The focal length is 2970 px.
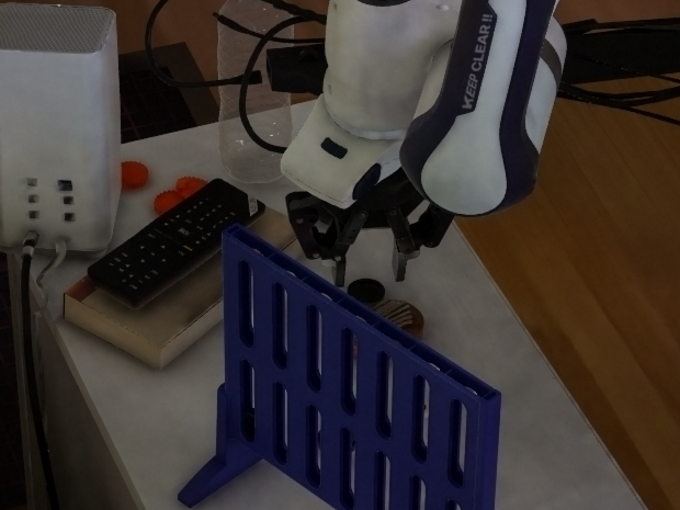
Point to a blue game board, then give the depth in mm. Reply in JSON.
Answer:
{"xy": [442, 474], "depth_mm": 2070}

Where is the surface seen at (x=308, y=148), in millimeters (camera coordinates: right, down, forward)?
(-24, -81, 2248)

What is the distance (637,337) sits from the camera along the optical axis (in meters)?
3.35

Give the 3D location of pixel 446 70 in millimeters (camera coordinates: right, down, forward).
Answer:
(75, -129, 2083)

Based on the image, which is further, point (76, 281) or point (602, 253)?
point (602, 253)

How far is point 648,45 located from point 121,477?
550 mm

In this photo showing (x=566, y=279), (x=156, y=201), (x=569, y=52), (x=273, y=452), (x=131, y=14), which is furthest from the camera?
(x=131, y=14)

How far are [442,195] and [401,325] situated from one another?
27.1 cm

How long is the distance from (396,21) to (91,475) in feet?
1.76

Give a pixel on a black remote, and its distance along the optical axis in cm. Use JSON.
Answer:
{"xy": [178, 238], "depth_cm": 242.5}

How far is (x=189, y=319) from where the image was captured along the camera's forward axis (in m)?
2.39

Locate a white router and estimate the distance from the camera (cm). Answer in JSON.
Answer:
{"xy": [70, 91], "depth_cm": 236.8}

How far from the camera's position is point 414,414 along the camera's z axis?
2.06 metres

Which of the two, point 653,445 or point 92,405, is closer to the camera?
point 92,405

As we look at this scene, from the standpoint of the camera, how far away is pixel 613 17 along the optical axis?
12.571ft

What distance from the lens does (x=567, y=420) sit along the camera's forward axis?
2341 mm

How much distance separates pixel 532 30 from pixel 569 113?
1.65m

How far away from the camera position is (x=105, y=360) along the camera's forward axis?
94.13 inches

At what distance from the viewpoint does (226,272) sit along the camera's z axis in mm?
2149

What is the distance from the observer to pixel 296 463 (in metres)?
2.20
